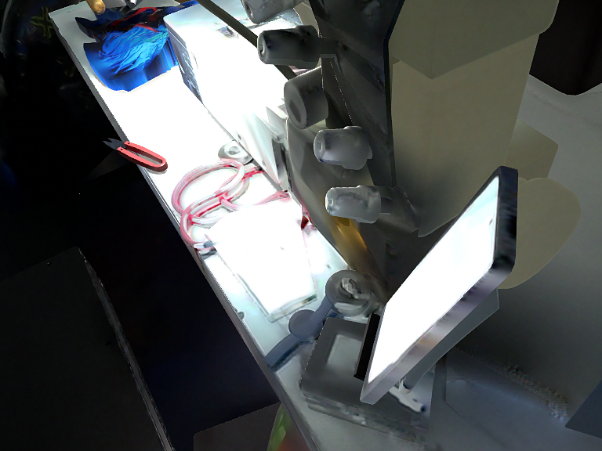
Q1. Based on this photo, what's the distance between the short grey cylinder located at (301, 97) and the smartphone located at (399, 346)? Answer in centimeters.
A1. 18 cm

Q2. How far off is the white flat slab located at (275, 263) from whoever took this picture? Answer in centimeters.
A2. 49 cm

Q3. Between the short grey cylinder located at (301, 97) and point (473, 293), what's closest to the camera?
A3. Point (473, 293)

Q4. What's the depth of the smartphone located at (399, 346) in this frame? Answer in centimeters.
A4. 32 cm

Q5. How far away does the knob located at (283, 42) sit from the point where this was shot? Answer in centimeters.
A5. 30 cm

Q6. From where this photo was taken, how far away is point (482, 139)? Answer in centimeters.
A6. 35 cm

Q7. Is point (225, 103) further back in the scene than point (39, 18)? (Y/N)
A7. N

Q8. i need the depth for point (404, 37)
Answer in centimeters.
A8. 29 cm

